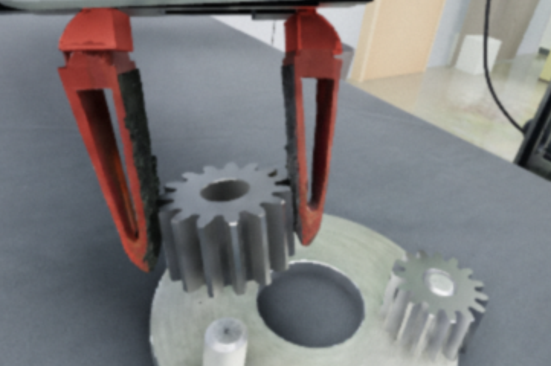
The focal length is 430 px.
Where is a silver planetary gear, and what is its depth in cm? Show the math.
Pixel: (254, 220)
Edges: (161, 239), (292, 221)
Apparent size = √((292 - 161)² + (239 - 221)²) = 132 px
Physical size ≈ 4.0 cm
Depth = focal length × physical size / apparent size = 430 × 4.0 / 132 = 13.0 cm
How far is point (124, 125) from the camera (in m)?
0.12
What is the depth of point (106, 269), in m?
0.20
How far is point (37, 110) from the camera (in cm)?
32.4
